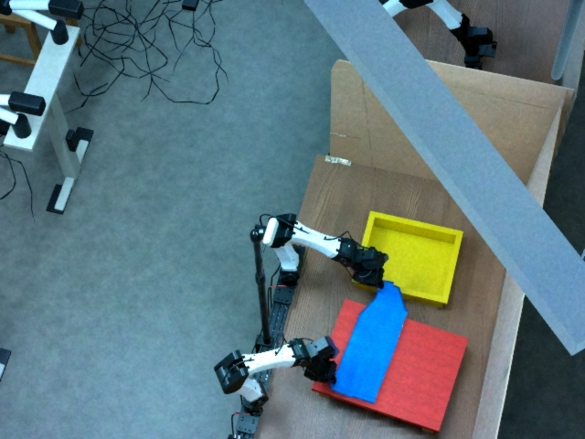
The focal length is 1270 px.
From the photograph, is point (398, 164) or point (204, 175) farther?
point (204, 175)

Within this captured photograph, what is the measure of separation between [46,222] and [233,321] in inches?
38.34

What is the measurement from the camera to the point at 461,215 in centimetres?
483.0

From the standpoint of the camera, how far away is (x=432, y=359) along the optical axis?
445.0 cm

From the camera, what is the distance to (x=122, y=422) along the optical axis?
206.50 inches

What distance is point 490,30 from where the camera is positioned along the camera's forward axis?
4.986 metres

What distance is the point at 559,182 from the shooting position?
572.6 cm

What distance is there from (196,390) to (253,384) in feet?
3.510

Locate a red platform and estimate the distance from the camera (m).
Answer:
(410,396), 4.390 m

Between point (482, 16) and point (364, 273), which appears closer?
point (364, 273)

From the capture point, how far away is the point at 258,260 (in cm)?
395.3

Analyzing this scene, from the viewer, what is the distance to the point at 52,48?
17.108 feet

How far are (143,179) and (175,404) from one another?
1.085 meters

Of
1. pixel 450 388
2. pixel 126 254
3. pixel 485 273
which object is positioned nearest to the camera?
pixel 450 388

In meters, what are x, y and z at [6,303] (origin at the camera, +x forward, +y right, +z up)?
(5.501, -1.233, -0.361)

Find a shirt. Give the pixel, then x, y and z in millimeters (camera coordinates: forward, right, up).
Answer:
(363, 355), at (4453, 247, -474)

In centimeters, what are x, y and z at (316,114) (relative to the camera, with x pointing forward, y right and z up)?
(591.4, 11.2, 48.6)

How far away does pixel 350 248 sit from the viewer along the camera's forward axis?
4.371 meters

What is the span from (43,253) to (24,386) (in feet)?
2.020
